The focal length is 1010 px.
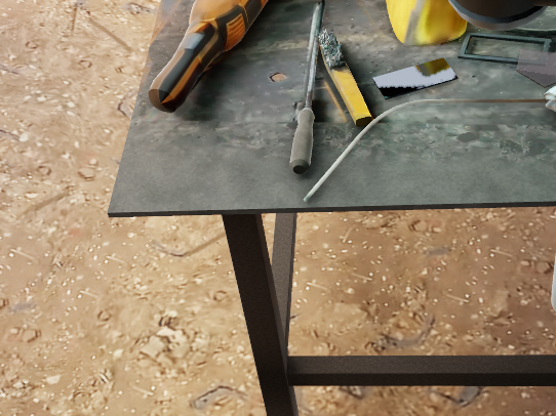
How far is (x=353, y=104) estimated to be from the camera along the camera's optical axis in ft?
4.547

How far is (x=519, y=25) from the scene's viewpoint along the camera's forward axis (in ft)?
2.970

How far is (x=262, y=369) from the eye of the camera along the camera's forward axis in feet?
5.698

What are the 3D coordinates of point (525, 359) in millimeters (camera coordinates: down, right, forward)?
(252, 414, 1713)

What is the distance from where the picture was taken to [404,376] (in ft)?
5.668

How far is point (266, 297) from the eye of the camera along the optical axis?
5.250 ft

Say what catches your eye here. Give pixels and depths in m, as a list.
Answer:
- rectangular glass plate [409,83]: 1.421 m
- yellow wire brush [348,84]: 1.416 m

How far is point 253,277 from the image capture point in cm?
156.7

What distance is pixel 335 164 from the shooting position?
1303mm

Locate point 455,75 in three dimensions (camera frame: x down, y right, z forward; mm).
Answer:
(-187, 251, 1422)

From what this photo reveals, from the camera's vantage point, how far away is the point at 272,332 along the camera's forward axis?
166.2 centimetres
